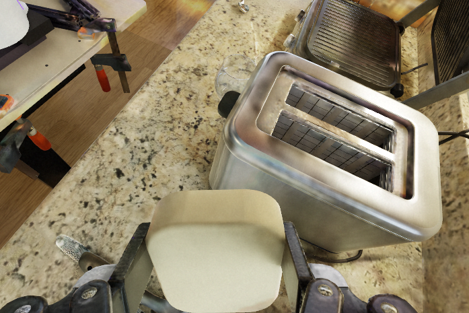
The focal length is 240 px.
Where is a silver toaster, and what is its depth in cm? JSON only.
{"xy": [332, 141], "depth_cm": 31.8}
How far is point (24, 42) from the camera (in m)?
0.520
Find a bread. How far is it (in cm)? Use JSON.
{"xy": [204, 274], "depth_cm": 12.6}
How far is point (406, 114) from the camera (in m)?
0.326
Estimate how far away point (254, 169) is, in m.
0.275
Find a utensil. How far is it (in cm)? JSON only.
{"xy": [72, 244], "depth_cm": 35.1}
